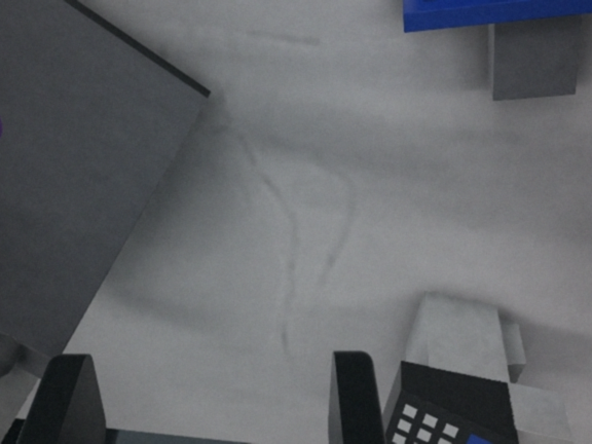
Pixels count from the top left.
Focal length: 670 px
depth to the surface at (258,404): 33.1 centimetres.
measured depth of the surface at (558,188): 24.3 centimetres.
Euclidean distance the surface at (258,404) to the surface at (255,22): 19.1 centimetres.
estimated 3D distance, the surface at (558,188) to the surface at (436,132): 5.0 centimetres.
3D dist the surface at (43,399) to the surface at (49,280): 4.6 centimetres.
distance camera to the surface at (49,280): 14.0 centimetres.
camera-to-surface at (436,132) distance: 23.6 centimetres.
